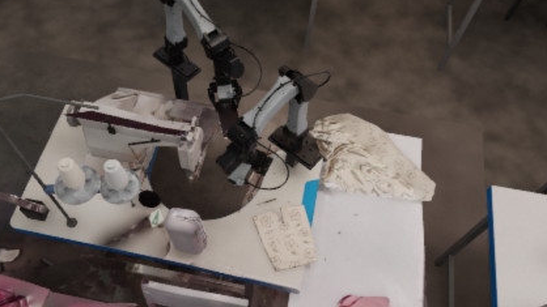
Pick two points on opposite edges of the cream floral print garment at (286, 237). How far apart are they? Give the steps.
Physical span ≈ 18.9 cm
Edge pixels: (263, 244), (311, 230)
Span in pixels = √((311 - 263)² + (244 - 230)²) = 50 px
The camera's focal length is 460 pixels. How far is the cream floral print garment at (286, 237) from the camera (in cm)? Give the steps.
Distance = focal length × physical span / span in pixels = 460 × 18.9 / 50 = 173.9 cm
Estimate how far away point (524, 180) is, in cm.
271.5
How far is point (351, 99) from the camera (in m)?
2.97
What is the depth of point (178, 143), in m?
1.64
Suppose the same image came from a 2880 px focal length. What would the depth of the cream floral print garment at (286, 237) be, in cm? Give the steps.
Distance = focal length × physical span / span in pixels = 2880 × 18.9 / 50 = 1088.6 cm
